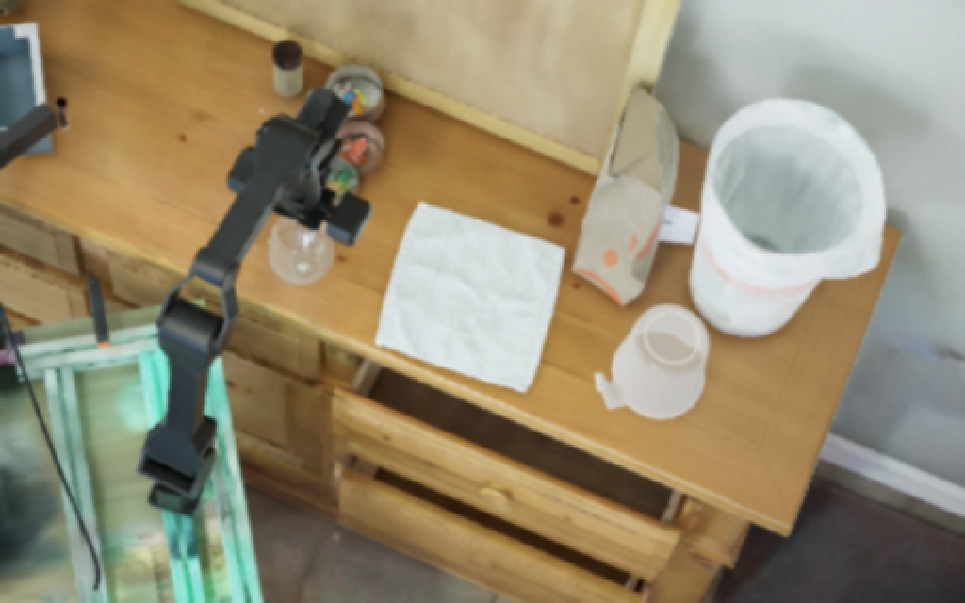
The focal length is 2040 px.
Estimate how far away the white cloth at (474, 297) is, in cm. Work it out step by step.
Actual span ≈ 23.1 cm
Edge pixels: (392, 271), (550, 321)
Span in pixels = √((550 − 392)² + (321 − 271)²) = 166 px
Distance from the camera = focal length × actual span / span in pixels = 2040 × 23.1 / 166 = 283.9 cm
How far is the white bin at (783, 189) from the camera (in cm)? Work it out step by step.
Actual span ≈ 23.4 cm
Edge pixels: (701, 207), (881, 235)
Span in pixels = √((881 − 701)² + (235 − 207)²) = 182 px
Distance from the camera = focal length × actual span / span in pixels = 2040 × 23.4 / 182 = 262.3 cm
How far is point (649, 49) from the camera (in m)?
2.654
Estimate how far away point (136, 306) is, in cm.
308.0
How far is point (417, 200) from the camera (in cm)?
290.0
